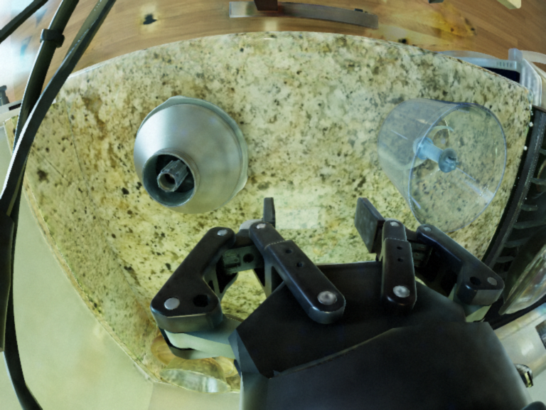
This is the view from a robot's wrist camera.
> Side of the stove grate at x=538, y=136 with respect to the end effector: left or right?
right
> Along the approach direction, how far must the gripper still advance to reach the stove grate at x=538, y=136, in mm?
106
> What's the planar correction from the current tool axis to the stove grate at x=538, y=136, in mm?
right 428 and up 85
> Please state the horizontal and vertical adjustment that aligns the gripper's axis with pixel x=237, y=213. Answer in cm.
left 7.9 and down 7.3
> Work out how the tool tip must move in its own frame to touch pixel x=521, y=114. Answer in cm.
right 38.5, up 11.1 and forward 12.6
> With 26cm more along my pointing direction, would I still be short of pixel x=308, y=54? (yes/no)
no
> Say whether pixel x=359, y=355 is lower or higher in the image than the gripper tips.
lower
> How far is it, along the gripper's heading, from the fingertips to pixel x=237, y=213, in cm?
13.8
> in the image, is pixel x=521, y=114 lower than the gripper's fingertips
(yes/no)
no
